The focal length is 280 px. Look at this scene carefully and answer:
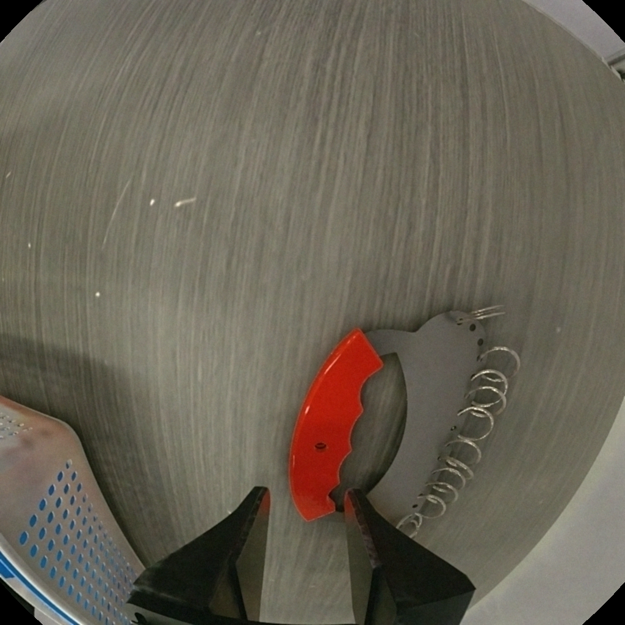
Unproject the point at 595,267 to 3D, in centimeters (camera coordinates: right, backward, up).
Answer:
(18.5, -11.9, 2.9)

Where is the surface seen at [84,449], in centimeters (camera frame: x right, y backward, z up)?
(-15.7, -13.5, -9.5)

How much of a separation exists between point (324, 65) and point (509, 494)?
0.30 metres

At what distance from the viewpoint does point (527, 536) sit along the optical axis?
0.17m

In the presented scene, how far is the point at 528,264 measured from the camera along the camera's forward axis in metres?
0.12

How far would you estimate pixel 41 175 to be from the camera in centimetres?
10.3

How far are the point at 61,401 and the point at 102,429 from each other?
0.04 meters

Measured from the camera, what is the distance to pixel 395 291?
120 millimetres

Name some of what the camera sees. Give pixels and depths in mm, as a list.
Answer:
- white plastic basket (36, 445): 90 mm

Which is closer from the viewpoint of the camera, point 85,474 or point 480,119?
point 480,119

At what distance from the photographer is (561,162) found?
107 millimetres

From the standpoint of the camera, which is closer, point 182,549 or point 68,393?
point 182,549

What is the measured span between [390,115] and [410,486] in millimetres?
193

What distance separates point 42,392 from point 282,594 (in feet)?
0.85

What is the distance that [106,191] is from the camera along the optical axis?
0.354 feet

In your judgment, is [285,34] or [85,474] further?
[85,474]

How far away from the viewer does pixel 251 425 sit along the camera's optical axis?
13.0cm

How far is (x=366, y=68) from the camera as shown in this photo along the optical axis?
10.0 centimetres
